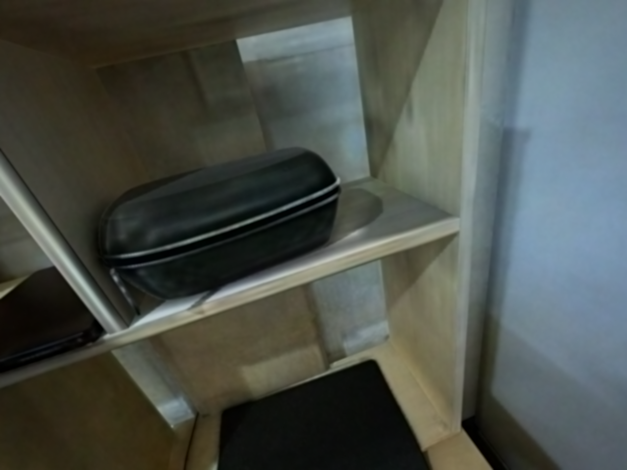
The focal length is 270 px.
Prompt: What's the minimum gripper opening that fits around the black zip case, in mm?
Response: 133 mm

Prompt: How far does the camera sit from the black zip case, in mm?
Response: 254 mm

